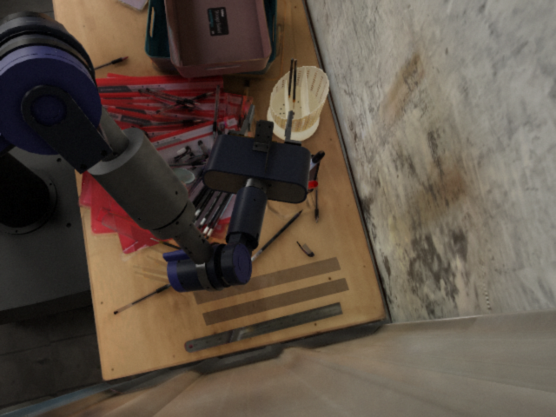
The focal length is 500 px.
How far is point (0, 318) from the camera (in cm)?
145.1
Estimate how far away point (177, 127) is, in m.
1.108
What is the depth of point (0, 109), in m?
0.349
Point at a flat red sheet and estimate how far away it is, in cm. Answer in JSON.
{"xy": [148, 109], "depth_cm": 111.6}
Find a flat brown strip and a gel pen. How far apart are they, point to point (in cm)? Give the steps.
Flat brown strip: pixel (239, 307), depth ≈ 102.4 cm
Gel pen: pixel (122, 309), depth ≈ 100.5 cm
Gap in the image plane ≈ 23.0 cm
Depth gap = 102.4 − 100.5 = 1.9 cm
Straight-line distance = √(gap in the image plane² + depth gap²) = √(23.0² + 1.9²) = 23.1 cm
